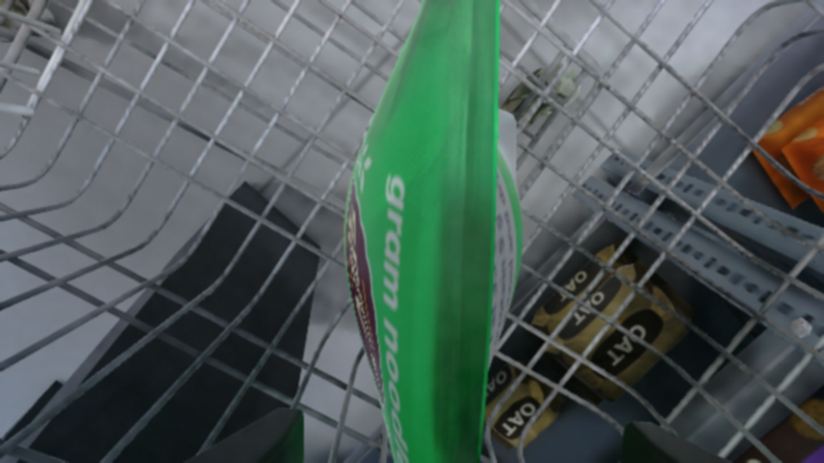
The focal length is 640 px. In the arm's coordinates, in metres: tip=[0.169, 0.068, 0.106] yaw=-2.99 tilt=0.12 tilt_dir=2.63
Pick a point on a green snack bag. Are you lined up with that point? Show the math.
Green snack bag: pixel (435, 327)
Where the gripper would land: (434, 344)
Gap right in the picture: about 0.001 m
Gap up in the picture: about 0.004 m
Picture right, in the arm's axes = (cos(yaw), sin(yaw)) = (cos(-2.99), sin(-2.99)) = (-0.989, -0.151)
Picture up, in the arm's axes = (-sin(yaw), cos(yaw)) = (0.151, -0.989)
Move = gap right * picture right + gap up * picture up = 0.001 * (-0.989, -0.151) + 0.004 * (0.151, -0.989) = (0.000, -0.004) m
Goal = tip + move = (0.169, 0.068) + (0.000, -0.004) = (0.169, 0.064) m
Length of the move = sqrt(0.000^2 + (-0.004)^2) = 0.004 m
Lined up (within 0.02 m)? 0.004 < 0.02, so yes
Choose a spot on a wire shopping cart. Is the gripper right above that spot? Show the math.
Wire shopping cart: pixel (36, 16)
Where the gripper would land: (434, 344)
Gap right in the picture: about -0.204 m
Gap up in the picture: about 0.074 m
Picture right, in the arm's axes = (cos(yaw), sin(yaw)) = (cos(-2.99), sin(-2.99)) = (-0.989, -0.151)
Picture up, in the arm's axes = (-sin(yaw), cos(yaw)) = (0.151, -0.989)
Move = gap right * picture right + gap up * picture up = -0.204 * (-0.989, -0.151) + 0.074 * (0.151, -0.989) = (0.213, -0.042) m
Goal = tip + move = (0.169, 0.068) + (0.213, -0.042) = (0.382, 0.026) m
Length of the move = sqrt(0.213^2 + (-0.042)^2) = 0.217 m
Lined up (within 0.02 m)? 0.217 >= 0.02, so no
